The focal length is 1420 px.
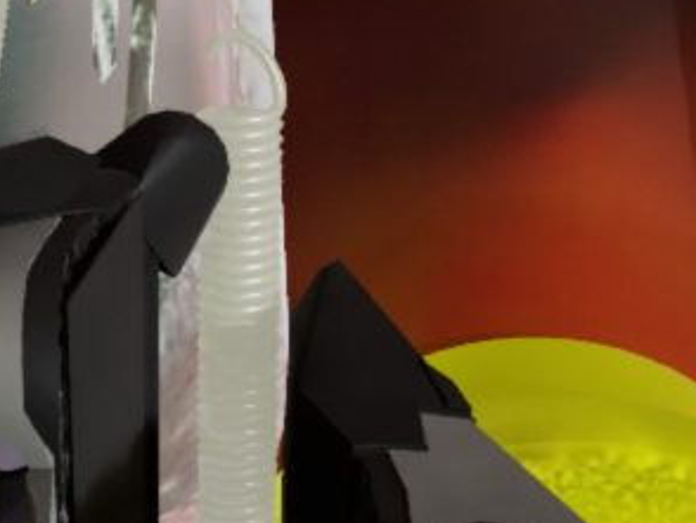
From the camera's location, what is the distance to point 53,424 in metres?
0.096

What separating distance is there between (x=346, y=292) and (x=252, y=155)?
1.6cm

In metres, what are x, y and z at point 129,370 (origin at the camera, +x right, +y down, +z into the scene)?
(-0.018, 0.009, 0.115)

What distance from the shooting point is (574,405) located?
18.9 centimetres

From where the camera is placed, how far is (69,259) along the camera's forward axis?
10.2 cm

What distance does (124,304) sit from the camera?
0.364 ft

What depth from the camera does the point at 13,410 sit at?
9.5cm

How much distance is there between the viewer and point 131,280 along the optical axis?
0.366ft

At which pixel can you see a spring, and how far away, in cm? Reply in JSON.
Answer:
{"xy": [226, 467], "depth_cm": 14.4}

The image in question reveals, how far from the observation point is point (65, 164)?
10.8 cm

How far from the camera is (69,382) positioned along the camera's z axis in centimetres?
10.2

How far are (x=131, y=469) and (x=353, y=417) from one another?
0.019 metres

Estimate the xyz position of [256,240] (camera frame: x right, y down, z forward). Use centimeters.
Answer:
(-0.9, -0.2, 13.6)
